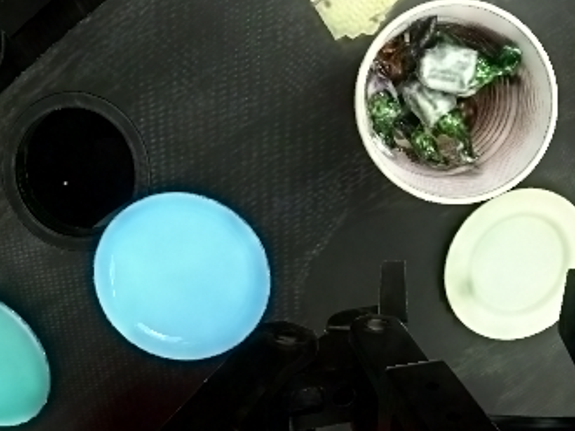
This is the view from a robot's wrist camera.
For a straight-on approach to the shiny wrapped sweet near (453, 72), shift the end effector 3 millimetres left and 58 millimetres up.
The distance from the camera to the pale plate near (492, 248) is 335 millimetres.
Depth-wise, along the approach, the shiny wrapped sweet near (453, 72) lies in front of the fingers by 76 millimetres.
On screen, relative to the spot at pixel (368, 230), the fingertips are lower.
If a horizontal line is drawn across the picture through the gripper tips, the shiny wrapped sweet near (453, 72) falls above it.
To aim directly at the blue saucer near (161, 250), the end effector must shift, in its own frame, down.
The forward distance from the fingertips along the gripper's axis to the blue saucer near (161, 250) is 122 millimetres.
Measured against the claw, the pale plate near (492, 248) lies right.
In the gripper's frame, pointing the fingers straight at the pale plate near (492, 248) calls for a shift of 34 millimetres right and 49 millimetres down.
